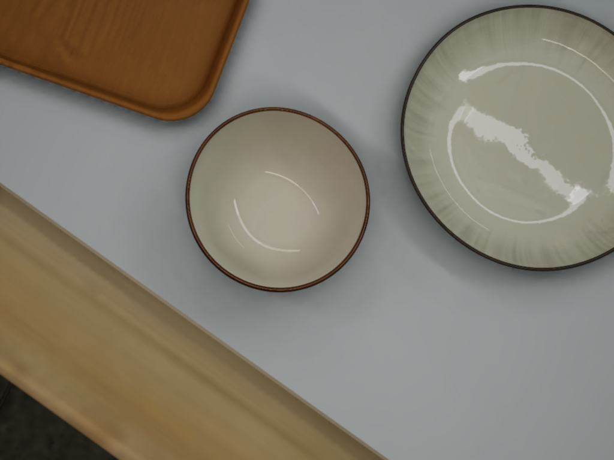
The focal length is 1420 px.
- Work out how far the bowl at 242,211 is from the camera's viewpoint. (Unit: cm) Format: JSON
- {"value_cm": 93.5}
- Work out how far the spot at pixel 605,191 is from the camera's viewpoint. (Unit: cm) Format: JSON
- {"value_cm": 94.9}
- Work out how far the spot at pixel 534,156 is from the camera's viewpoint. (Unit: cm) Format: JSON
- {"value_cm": 95.1}
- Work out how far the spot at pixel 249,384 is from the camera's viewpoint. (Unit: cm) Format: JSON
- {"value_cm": 93.9}
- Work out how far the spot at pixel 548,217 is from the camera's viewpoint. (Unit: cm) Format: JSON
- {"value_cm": 94.3}
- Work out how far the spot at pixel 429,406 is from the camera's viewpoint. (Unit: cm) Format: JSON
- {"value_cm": 92.2}
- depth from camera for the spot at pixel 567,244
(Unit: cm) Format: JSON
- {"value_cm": 93.6}
